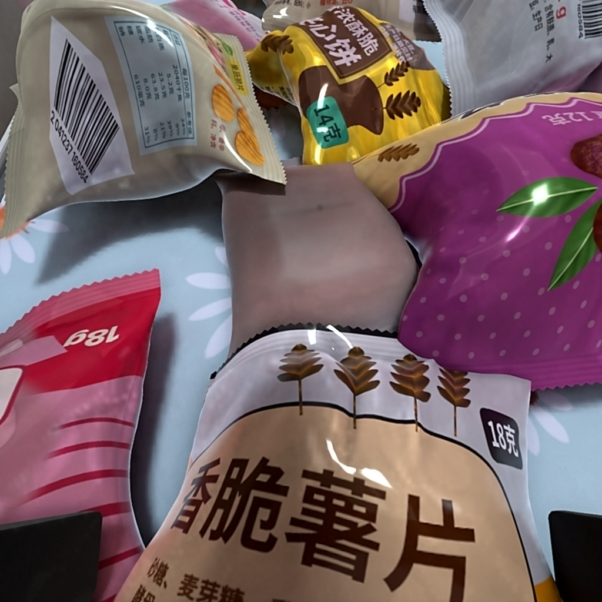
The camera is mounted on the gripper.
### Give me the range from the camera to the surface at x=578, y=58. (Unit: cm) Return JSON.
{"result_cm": 10.9}

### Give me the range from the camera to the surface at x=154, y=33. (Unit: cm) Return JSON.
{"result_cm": 9.3}

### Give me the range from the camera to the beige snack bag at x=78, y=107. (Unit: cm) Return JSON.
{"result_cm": 9.9}

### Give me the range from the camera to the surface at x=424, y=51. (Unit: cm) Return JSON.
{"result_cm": 12.9}

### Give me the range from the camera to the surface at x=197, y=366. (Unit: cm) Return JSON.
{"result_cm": 11.2}

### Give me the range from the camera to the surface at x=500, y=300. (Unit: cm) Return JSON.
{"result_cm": 7.5}

